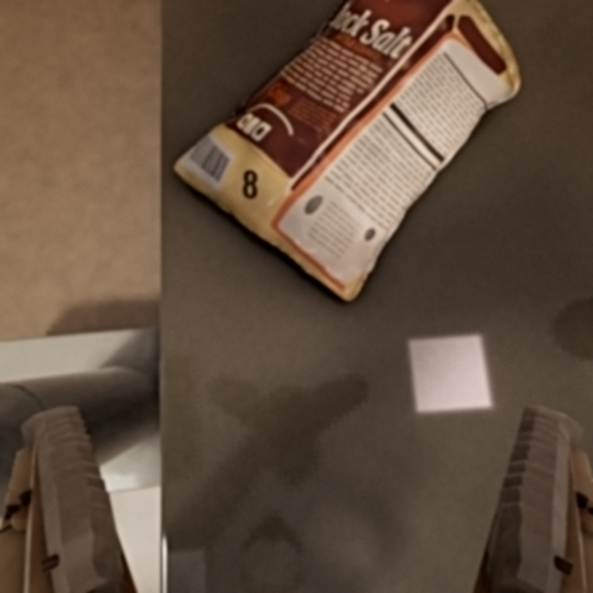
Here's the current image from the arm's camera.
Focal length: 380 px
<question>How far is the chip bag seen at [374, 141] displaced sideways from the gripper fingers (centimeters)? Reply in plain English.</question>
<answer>5.6 cm to the right.</answer>
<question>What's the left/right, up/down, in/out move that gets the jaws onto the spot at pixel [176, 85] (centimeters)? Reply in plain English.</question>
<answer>10.7 cm to the left, 16.0 cm up and 23.9 cm forward, gripper frame.</answer>
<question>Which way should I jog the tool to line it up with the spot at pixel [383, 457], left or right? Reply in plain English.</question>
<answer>Right, as far as I can tell.</answer>
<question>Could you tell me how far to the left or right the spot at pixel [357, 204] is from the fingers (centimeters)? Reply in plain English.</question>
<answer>Probably 4.3 cm to the right.</answer>
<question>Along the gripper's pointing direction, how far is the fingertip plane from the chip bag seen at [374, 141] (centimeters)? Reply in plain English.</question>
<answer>16.8 cm.</answer>
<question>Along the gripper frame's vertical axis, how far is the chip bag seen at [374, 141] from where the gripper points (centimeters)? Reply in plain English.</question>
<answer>The chip bag seen at [374, 141] is 11.0 cm up.</answer>
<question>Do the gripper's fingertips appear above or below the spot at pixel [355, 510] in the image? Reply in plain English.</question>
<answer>The gripper's fingertips appear above the spot at pixel [355, 510] in the image.</answer>
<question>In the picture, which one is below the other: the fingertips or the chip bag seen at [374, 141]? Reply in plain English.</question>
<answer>The fingertips appear below the chip bag seen at [374, 141] in the picture.</answer>
